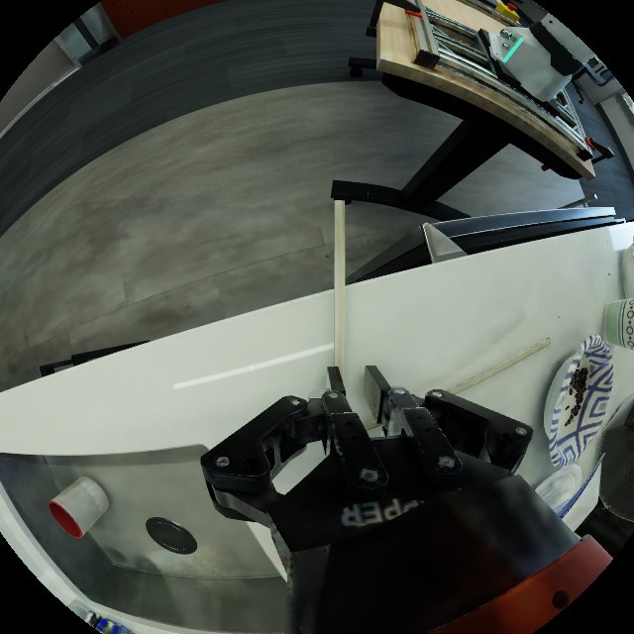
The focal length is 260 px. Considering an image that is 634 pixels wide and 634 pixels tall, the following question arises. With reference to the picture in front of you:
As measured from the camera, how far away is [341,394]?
0.12m

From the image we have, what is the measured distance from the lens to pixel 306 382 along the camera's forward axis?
0.18 meters

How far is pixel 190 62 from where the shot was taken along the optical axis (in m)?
0.96

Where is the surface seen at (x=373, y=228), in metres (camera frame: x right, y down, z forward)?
(0.240, -0.374, 1.054)

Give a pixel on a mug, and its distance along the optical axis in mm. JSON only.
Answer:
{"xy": [89, 506], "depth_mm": 259}

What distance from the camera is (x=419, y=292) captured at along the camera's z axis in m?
0.18

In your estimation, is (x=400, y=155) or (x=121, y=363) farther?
(x=400, y=155)

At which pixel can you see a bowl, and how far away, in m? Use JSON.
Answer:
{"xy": [601, 370], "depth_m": 0.180}

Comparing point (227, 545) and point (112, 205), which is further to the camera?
point (112, 205)

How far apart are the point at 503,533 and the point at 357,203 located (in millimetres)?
1155

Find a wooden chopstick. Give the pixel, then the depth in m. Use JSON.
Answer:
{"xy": [339, 339], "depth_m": 0.177}

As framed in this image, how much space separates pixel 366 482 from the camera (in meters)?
0.06

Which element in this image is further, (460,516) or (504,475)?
(504,475)

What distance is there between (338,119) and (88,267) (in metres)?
1.43

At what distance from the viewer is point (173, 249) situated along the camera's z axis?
98.8 cm

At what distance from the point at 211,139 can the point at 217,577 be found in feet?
5.16

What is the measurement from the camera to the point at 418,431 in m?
0.09

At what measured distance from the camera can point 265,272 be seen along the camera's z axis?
40.22 inches

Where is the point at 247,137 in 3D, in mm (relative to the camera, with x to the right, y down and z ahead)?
(-326, -838, 1003)
